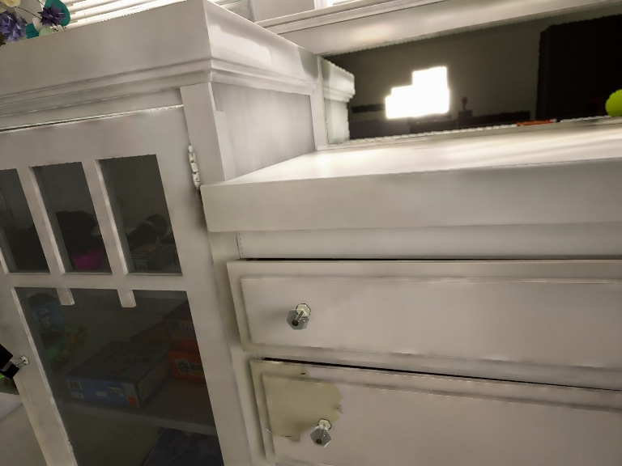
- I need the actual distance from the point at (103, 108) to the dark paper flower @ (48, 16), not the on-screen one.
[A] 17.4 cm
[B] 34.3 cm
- B
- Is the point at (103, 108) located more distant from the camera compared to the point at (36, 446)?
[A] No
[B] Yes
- A
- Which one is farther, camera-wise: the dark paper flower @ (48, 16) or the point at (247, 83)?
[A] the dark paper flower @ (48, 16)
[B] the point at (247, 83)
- A
